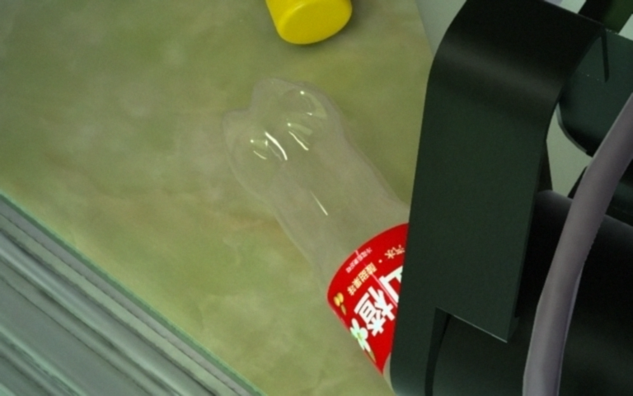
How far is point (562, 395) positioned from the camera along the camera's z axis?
42.7 cm

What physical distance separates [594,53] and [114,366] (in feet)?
1.776

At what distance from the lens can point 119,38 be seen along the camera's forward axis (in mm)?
1010

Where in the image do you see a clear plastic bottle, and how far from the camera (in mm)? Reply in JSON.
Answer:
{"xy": [344, 238], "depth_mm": 856}

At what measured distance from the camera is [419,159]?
41.3 cm

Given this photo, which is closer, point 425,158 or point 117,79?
point 425,158

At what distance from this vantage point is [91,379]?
2.972ft

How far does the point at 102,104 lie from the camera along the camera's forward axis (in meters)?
0.989

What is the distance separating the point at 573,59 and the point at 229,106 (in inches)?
23.43

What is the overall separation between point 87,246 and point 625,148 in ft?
1.963

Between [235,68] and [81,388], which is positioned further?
[235,68]

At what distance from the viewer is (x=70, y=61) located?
1007 millimetres

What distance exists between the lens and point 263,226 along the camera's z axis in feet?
3.067

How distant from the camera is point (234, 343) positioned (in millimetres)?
904

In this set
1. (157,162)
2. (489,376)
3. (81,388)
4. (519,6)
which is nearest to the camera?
(519,6)

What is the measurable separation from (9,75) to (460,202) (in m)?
0.631

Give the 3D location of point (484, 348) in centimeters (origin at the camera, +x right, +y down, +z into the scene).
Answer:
(3.8, 3.4, 43.5)

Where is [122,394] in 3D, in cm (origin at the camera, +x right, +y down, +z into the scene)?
(-9.2, 9.3, 89.9)
